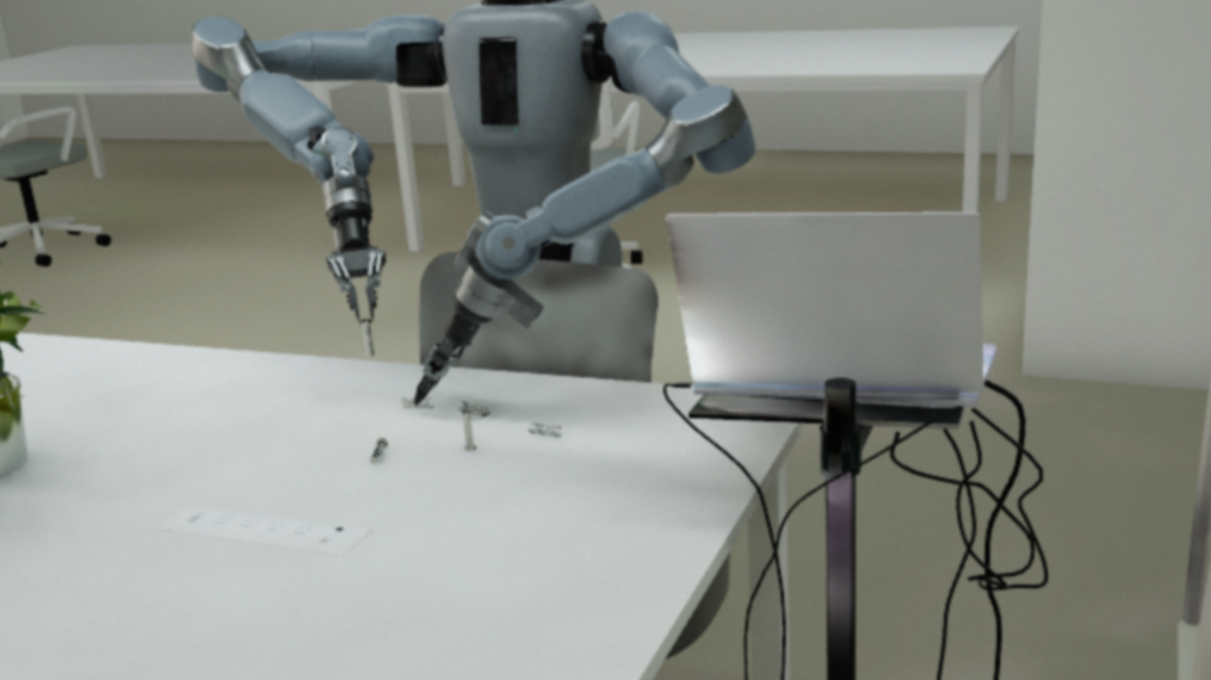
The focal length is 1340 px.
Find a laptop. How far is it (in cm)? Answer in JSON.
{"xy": [914, 286], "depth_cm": 153.8}
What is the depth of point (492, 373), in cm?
224.8
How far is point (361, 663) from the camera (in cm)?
145.0
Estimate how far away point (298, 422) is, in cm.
210.3
